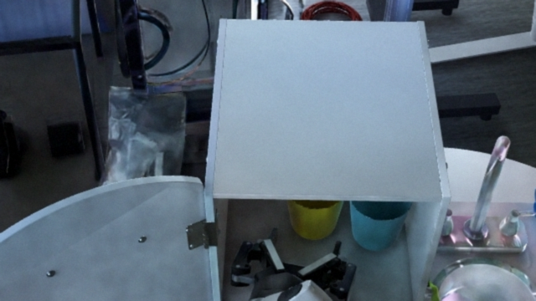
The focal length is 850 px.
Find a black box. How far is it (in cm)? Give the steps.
Pixel: (80, 143)
Edge pixels: (48, 142), (81, 136)
Size in pixels = √((81 - 48)² + (142 - 136)²) = 34 px
Physical size ≈ 11.5 cm
Depth = focal length · physical size / size in pixels = 850 · 11.5 / 34 = 287.5 cm
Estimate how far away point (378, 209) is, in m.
1.12
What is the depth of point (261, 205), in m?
1.15
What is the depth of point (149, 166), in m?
2.87
